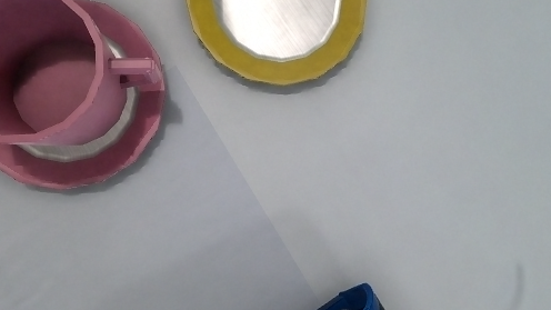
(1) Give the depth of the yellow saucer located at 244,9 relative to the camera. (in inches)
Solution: 10.3
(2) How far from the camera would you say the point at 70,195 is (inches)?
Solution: 10.0
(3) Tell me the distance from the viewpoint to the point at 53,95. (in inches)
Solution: 9.8
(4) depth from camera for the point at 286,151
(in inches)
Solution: 10.3
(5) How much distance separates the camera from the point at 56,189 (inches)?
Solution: 10.0
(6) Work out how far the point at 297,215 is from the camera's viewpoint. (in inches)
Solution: 10.2
